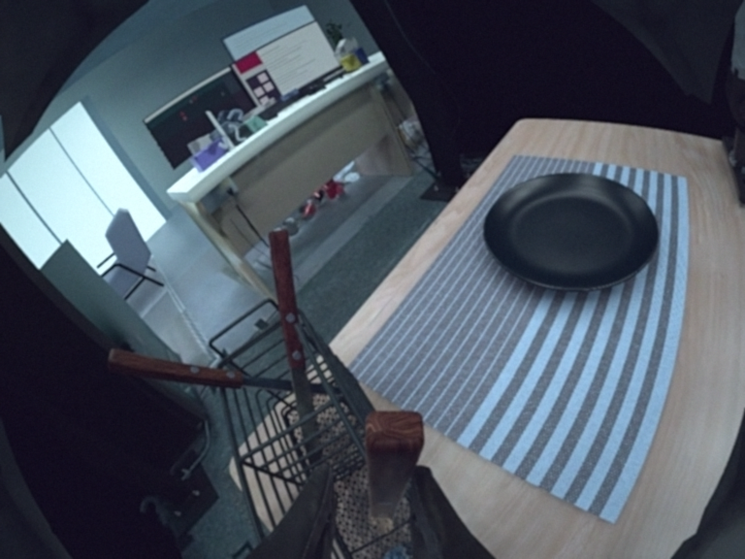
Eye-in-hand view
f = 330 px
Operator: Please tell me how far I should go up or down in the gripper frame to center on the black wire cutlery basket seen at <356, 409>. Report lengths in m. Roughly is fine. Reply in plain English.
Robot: The up/down offset of the black wire cutlery basket seen at <356, 409> from the tool axis, in the gripper frame, is 0.03 metres down.
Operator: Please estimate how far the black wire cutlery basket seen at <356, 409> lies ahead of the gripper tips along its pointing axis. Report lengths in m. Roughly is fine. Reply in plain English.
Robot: Measured along the approach axis, the fingertips are short of the black wire cutlery basket seen at <356, 409> by 0.07 metres.
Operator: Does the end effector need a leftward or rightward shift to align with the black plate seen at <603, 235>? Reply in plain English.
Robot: Measured against the claw, the black plate seen at <603, 235> lies right.
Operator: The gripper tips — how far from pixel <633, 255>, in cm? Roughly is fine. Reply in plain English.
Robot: From the end effector fingertips to pixel <633, 255> it is 34 centimetres.
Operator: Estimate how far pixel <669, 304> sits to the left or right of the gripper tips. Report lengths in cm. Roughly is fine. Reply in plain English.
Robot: The side-to-side move that centers the gripper on pixel <669, 304> is 29 centimetres to the right.
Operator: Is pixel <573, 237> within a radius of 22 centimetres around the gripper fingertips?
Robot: nope
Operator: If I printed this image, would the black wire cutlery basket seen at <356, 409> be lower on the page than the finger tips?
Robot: Nope.
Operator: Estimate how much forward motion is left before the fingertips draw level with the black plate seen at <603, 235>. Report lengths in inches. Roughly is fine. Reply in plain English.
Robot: The gripper's remaining advance to be level with the black plate seen at <603, 235> is 10 inches.
